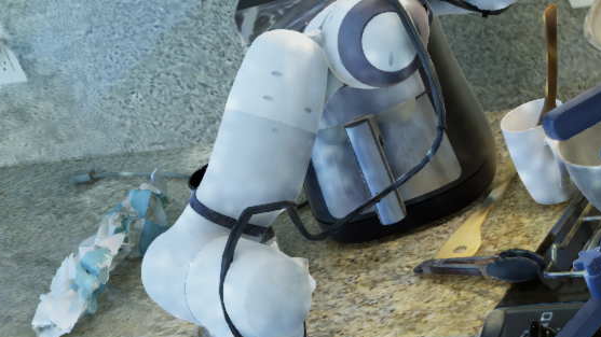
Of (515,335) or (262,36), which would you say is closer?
(262,36)

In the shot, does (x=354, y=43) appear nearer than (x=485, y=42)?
Yes

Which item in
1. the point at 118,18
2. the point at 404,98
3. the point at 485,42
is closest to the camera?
the point at 404,98

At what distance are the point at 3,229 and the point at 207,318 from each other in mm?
1382

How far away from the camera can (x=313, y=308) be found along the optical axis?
13.599ft

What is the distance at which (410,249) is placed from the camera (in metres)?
4.194

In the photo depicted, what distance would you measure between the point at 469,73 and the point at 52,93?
0.762 m

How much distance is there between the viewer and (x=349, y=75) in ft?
11.438

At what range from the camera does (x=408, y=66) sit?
11.316 ft

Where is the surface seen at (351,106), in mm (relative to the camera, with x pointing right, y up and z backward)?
(69, 85, -4151)

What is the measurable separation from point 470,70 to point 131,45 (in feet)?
1.922

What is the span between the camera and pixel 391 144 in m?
4.167

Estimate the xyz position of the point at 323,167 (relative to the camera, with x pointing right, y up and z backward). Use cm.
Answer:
(3.1, 0.1, -419.9)

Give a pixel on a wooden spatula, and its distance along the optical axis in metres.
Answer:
(462,236), 4.156 metres

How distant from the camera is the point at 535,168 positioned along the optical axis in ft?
13.497

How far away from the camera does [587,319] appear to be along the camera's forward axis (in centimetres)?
317.7

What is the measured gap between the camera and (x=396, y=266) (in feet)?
13.659

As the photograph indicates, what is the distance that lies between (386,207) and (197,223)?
2.215 feet
